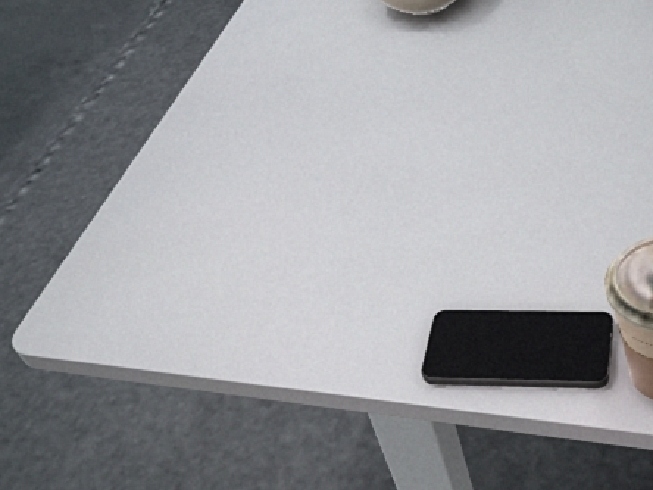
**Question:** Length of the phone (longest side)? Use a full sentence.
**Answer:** The true length of the phone, not its pixel size, is 6.7 inches.

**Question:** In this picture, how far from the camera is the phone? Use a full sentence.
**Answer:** The phone sits 34.7 inches from the camera.

